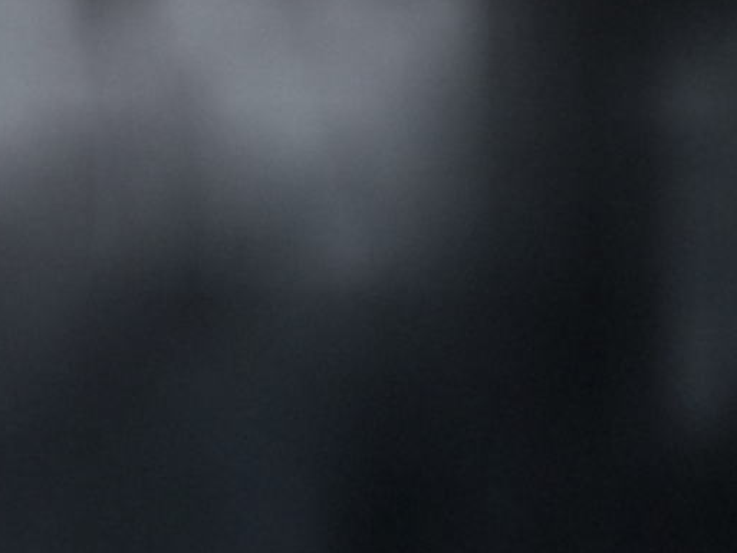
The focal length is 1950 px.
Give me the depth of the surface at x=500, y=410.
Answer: 8.4 centimeters
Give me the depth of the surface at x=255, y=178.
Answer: 8.4 centimeters
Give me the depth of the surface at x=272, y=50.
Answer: 8.5 centimeters
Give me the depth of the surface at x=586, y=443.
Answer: 8.4 centimeters
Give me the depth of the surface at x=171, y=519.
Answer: 8.3 centimeters
